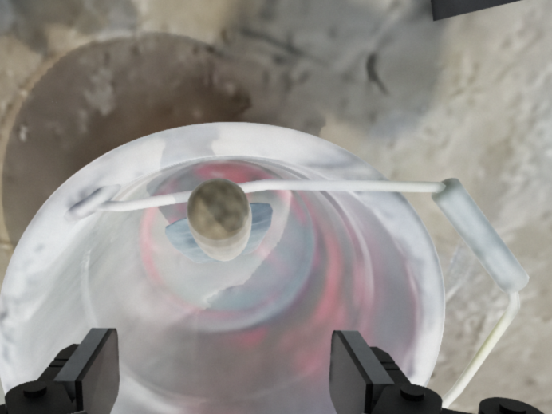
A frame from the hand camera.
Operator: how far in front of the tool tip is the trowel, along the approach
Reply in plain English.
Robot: 82 millimeters ahead.
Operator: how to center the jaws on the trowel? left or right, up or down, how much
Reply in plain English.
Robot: The move is 2 millimeters left and 23 millimeters up.
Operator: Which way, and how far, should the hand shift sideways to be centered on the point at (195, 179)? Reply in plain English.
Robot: 30 millimeters left.
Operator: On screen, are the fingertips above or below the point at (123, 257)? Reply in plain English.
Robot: In the picture, the fingertips are below the point at (123, 257).
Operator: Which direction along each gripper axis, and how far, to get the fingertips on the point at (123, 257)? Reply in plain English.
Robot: The TCP reaches the point at (123, 257) after a tool-frame translation of 97 millimeters left, 45 millimeters down and 330 millimeters forward.
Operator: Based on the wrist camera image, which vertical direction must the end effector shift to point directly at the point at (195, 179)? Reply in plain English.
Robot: Up, in its own frame.
